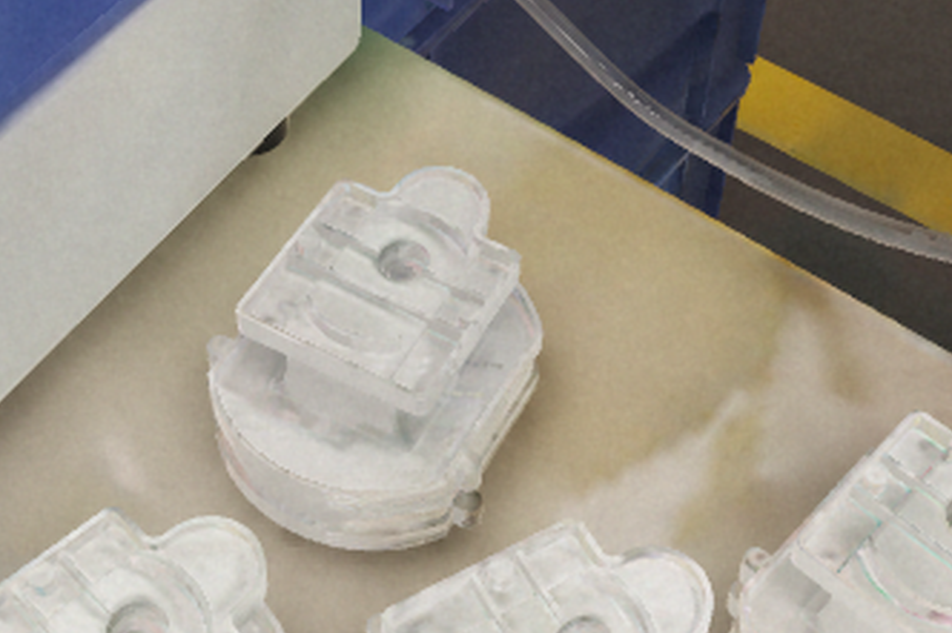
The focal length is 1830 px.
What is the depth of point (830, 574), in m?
0.34
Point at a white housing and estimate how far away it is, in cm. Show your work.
Pixel: (422, 379)
Endpoints: (350, 180), (401, 548)
Apparent span = √((401 − 350)² + (548 − 180)²) = 372 px
Actual span ≈ 7.9 cm
Depth = focal length × actual span / apparent span = 1830 × 7.9 / 372 = 38.9 cm
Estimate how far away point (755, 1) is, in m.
1.09
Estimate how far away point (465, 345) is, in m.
0.37
